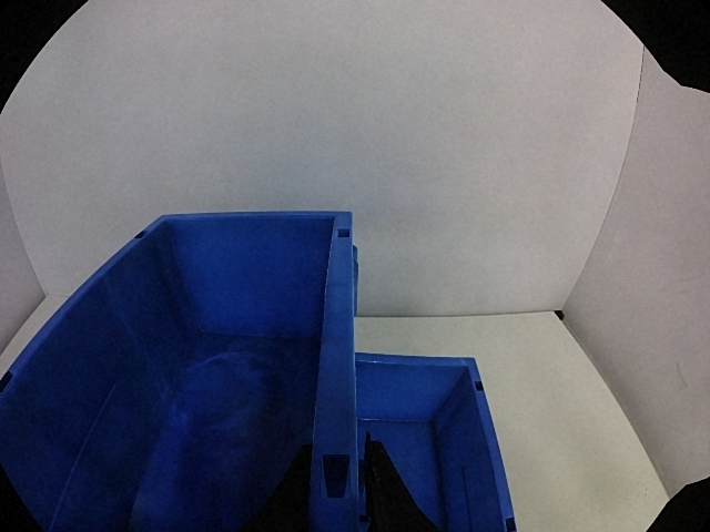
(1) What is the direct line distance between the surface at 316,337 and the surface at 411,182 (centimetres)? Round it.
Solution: 23 centimetres
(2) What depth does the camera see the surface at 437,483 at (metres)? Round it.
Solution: 0.26 metres
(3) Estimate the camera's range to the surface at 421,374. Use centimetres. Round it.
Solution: 28 centimetres
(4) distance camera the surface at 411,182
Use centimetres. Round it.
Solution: 37 centimetres
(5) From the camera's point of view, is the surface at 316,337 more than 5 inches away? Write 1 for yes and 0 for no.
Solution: 1
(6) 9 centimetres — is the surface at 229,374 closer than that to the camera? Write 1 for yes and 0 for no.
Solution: 0
